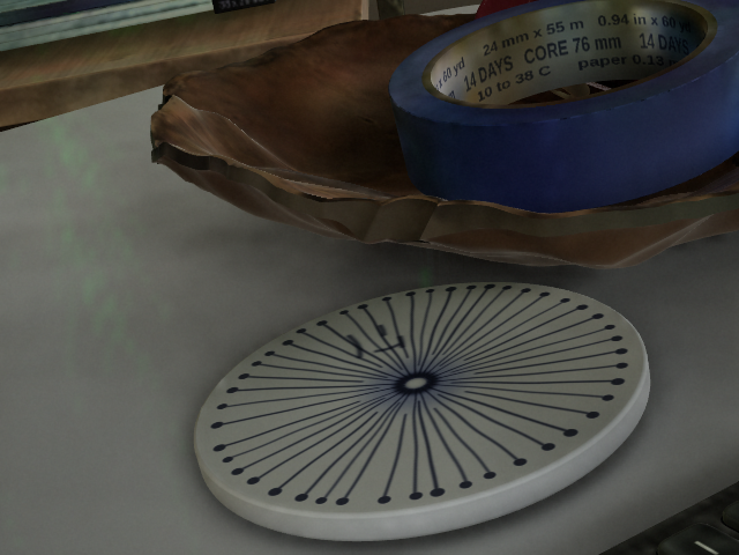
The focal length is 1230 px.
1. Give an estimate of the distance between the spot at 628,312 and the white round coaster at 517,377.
2.0 in
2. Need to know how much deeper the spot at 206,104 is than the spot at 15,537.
5.1 in
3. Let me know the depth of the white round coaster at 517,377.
10.7 in
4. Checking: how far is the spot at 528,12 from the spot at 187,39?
17.4 in
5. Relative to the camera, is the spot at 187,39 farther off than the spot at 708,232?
Yes
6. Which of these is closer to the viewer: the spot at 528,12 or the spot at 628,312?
The spot at 628,312
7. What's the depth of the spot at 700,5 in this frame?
12.9 in
